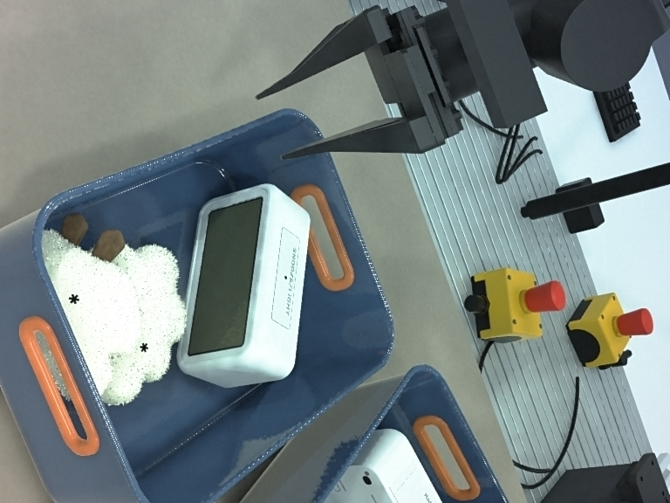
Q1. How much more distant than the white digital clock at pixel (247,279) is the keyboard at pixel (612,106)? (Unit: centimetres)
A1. 108 centimetres

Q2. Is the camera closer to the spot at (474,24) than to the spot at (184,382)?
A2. Yep

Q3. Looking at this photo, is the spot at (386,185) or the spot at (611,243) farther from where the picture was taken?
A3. The spot at (611,243)

